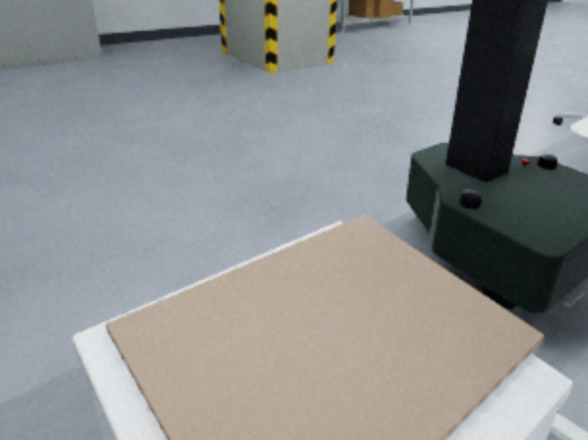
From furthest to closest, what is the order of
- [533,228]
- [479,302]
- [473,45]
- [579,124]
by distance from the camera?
[473,45]
[533,228]
[479,302]
[579,124]

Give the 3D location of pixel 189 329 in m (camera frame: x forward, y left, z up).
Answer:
(0.809, 0.168, -0.175)

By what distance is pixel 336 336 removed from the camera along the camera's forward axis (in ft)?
2.597

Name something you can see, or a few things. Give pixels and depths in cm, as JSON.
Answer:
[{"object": "white box", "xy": [523, 408], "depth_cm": 69.7}, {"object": "brown board", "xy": [270, 435], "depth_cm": 65.4}]

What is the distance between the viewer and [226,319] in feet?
2.711

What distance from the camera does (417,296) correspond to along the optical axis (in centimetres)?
87.0

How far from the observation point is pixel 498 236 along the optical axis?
1.294 metres

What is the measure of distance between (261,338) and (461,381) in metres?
0.319

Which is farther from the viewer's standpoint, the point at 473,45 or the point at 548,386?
the point at 473,45

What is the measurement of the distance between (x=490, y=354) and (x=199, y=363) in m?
0.460

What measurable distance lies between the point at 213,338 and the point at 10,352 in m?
0.884

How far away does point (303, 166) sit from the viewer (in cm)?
233.7

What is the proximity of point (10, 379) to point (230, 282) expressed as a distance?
78.1 centimetres

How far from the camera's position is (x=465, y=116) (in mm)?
1510

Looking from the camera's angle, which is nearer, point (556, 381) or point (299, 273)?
point (556, 381)

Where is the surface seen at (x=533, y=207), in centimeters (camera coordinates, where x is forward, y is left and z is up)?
(139.9, -74.6, 4.0)

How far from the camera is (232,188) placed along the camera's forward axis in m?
2.150

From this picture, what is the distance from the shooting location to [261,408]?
2.253ft
